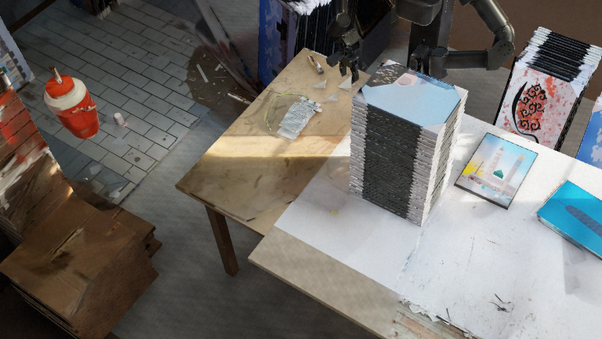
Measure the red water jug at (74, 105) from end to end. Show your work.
Physical size ≈ 31.5 cm
Endpoints: (50, 77), (97, 133)
Size in pixels = √((97 - 50)² + (133 - 77)²) = 73 px
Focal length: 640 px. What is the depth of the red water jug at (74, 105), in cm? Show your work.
Distance from the camera = focal length × physical size / size in pixels = 640 × 31.5 / 73 = 276.2 cm
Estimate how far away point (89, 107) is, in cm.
267.9
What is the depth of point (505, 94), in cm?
340.6
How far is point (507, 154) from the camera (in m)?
2.86
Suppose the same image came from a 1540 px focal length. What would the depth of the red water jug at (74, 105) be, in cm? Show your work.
Distance from the camera = focal length × physical size / size in pixels = 1540 × 31.5 / 73 = 664.5 cm
